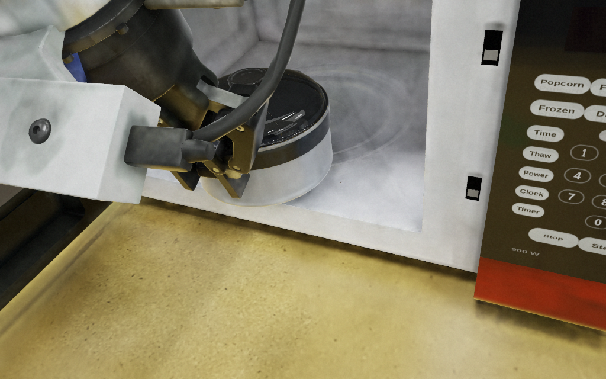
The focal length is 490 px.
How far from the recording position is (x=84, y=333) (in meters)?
0.407

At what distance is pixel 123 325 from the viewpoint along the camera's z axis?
40.8 cm

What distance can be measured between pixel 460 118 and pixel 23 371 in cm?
37.6

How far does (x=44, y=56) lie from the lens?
18.2 centimetres

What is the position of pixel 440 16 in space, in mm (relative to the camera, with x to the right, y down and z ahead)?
(75, -94, 267)

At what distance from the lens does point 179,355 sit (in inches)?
14.93

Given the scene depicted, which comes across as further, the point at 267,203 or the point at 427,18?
the point at 427,18

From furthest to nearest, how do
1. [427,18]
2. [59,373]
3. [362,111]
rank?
[427,18] > [362,111] > [59,373]

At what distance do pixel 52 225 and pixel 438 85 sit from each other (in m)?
0.370

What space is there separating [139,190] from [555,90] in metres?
0.195

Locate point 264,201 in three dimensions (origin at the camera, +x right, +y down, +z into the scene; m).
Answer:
(-0.031, 0.010, 0.393)

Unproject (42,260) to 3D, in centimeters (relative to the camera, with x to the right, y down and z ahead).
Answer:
(-23.2, 6.4, 43.7)

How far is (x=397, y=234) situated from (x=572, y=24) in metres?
0.208

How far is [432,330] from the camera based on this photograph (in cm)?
36.9

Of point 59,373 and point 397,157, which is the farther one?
point 397,157

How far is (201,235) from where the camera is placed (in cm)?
48.0

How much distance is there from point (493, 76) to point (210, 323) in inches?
10.99

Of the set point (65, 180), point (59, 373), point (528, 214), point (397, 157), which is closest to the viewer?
point (65, 180)

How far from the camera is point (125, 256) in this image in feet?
1.543

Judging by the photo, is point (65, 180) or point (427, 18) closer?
point (65, 180)

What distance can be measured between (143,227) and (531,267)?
0.361 m

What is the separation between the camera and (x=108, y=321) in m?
0.413

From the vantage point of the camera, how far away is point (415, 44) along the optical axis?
0.608 m
